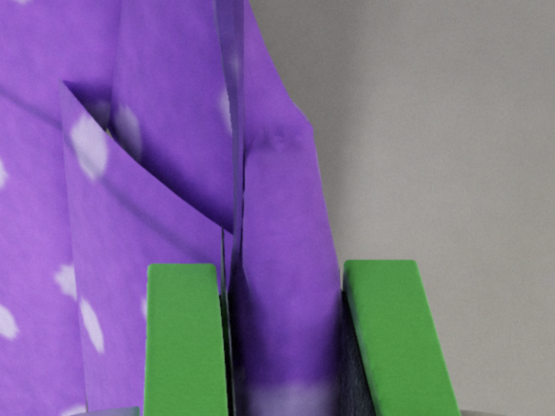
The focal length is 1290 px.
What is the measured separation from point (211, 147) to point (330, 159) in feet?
0.328

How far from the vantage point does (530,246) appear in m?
0.267

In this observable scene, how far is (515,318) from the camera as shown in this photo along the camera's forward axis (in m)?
0.279

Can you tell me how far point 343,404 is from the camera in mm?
134

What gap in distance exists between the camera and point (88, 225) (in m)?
0.186

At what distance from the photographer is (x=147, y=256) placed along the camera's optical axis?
0.564ft

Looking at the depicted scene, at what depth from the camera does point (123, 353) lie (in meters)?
0.191

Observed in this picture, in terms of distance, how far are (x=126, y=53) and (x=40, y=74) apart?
19 mm

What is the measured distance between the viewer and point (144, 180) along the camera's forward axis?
0.166 metres

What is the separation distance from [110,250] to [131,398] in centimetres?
2.7

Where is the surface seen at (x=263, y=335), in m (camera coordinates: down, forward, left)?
(0.013, 0.132, 0.001)

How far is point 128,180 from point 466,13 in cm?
8.9

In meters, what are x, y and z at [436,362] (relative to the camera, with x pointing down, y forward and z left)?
(0.014, 0.122, -0.015)

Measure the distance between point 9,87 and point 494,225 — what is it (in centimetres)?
11.4

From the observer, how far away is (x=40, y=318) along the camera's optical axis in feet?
0.723

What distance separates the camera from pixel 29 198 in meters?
0.203

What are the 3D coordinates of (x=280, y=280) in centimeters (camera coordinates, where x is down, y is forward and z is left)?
(0.7, 13.0, 0.0)
